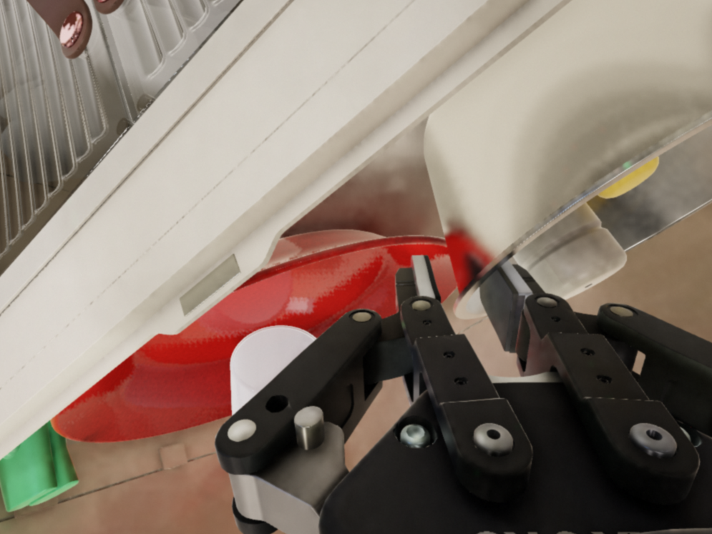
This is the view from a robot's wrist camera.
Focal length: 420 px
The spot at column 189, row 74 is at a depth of 13.5cm.
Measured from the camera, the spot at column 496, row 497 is 6.7cm away.
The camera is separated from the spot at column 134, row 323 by 14.4cm.
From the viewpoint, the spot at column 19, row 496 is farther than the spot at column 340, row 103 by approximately 10.9cm.
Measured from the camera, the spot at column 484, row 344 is 35.7cm away.
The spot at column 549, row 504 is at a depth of 6.9cm.
